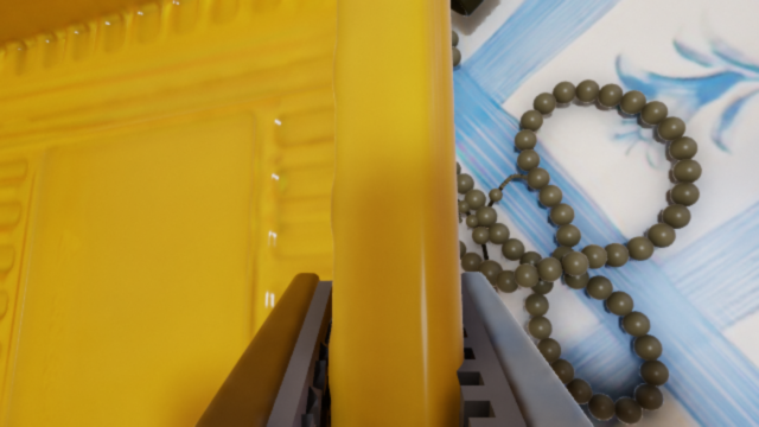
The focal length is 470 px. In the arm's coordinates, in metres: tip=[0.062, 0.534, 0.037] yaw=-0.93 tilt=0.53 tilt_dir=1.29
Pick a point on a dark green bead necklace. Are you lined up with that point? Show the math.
Dark green bead necklace: at (524, 276)
Where the gripper would land: (496, 315)
Offset right in the picture ~ 0.012 m
Offset up in the picture ~ 0.015 m
Picture right, in the arm's axes = (cos(yaw), sin(yaw)) = (cos(-0.93), sin(-0.93)) = (0.598, -0.802)
Picture up, in the arm's axes = (-sin(yaw), cos(yaw)) = (0.802, 0.598)
Move = offset right * picture right + offset up * picture up = 0.012 * (0.598, -0.802) + 0.015 * (0.802, 0.598) = (0.019, -0.001) m
Target = tip + move = (0.062, 0.534) + (0.019, -0.001) = (0.081, 0.533) m
Length of the move = sqrt(0.019**2 + (-0.001)**2) = 0.019 m
Lined up (within 0.02 m)? 0.019 < 0.02, so yes
